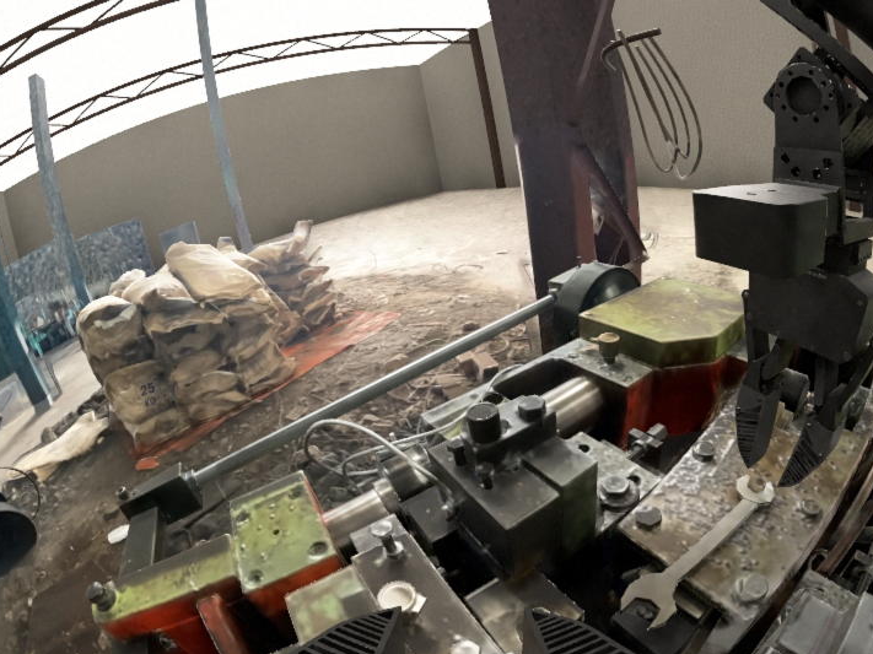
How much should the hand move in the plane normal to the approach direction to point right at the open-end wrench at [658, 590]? right 12.7 centimetres and down 6.0 centimetres
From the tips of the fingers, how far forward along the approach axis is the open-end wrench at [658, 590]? about 12.9 centimetres
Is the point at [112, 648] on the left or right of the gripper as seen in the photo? left
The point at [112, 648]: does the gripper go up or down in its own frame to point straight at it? down
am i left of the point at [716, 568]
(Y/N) Y
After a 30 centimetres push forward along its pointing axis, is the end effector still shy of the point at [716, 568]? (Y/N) N
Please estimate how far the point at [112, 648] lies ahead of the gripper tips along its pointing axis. about 14.4 centimetres
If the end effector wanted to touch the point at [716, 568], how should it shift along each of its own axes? right 17.7 centimetres, down 5.5 centimetres and forward 13.5 centimetres
